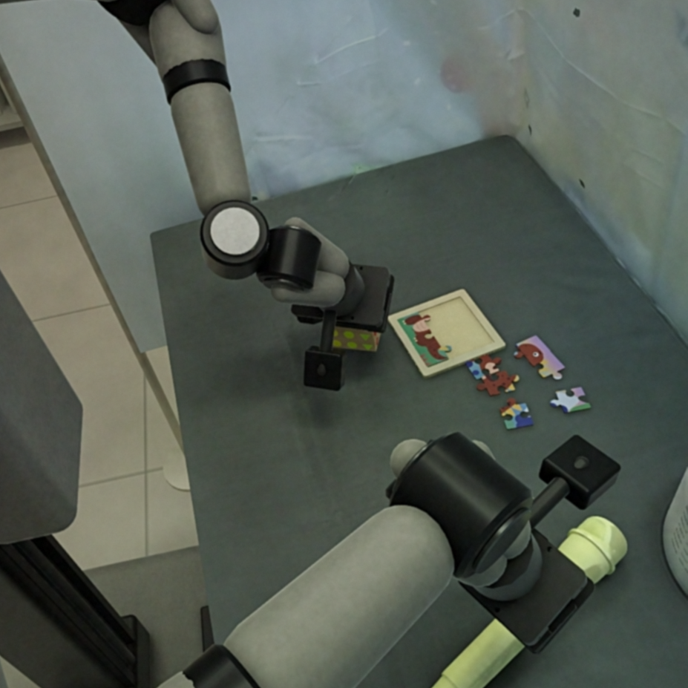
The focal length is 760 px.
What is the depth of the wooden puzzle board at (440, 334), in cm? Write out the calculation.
Physical size: about 11.0 cm
Endpoints: (405, 348), (485, 317)
Size in the image = sqrt((485 - 405)^2 + (348 - 317)^2) = 86 px
Depth = focal length * physical size / size in the image = 760 * 11.0 / 86 = 97.2 cm
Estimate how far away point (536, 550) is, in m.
0.522
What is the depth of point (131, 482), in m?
1.762
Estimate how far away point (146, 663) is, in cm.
125.1
